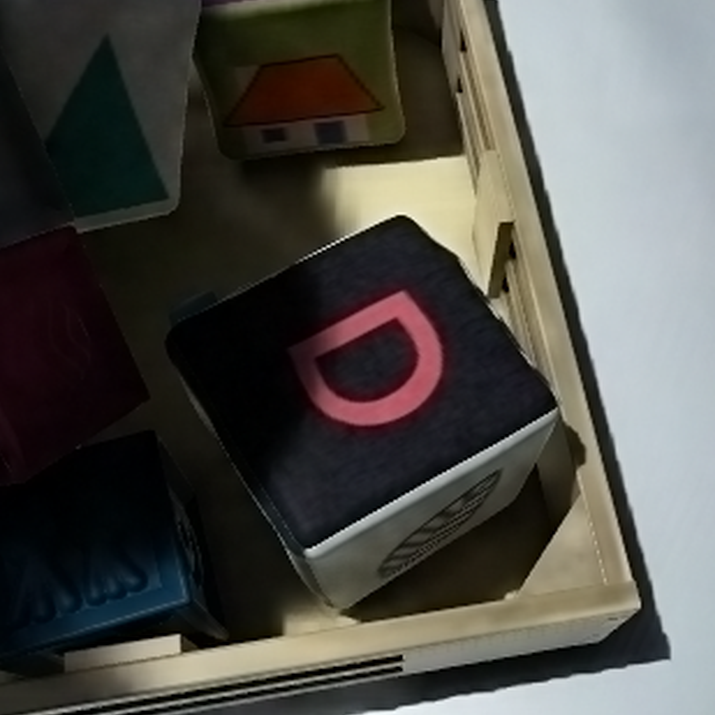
[INFO] point (133, 658) depth estimate (centimetres): 22.8
[INFO] lens-to-small multicoloured box at (318, 49) distance (centimetres): 31.7
[INFO] depth at point (130, 614) (centimetres): 22.8
